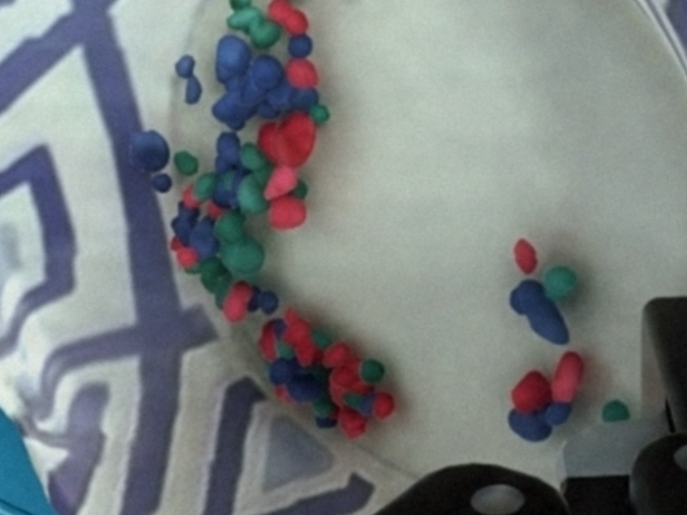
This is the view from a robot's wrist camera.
**Say the depth of the point at (x=399, y=322).
Options: 23.7 cm | 13.0 cm**
23.7 cm

**Tell me how far it is between the point at (x=399, y=322) and the gravel at pixel (x=300, y=98).
Options: 1.4 cm | 2.0 cm | 2.8 cm | 4.1 cm**
4.1 cm

**What's the camera depth reading for the gravel at pixel (x=300, y=98)?
Options: 22.7 cm | 15.0 cm | 34.3 cm | 9.9 cm**
22.7 cm

**Can you tell me whether the point at (x=64, y=206) or the point at (x=619, y=245) is closer to the camera?
Options: the point at (x=64, y=206) | the point at (x=619, y=245)**
the point at (x=619, y=245)

**Estimate the camera's range to the point at (x=310, y=225).
Options: 12.6 cm | 46.1 cm | 24.1 cm**
24.1 cm

**Which of these is closer to the viewer: the point at (x=573, y=296) or the point at (x=200, y=119)?
Options: the point at (x=200, y=119) | the point at (x=573, y=296)**
the point at (x=573, y=296)

**How far is the point at (x=201, y=84) to the point at (x=310, y=225)?
Options: 3.0 cm | 5.7 cm**
3.0 cm

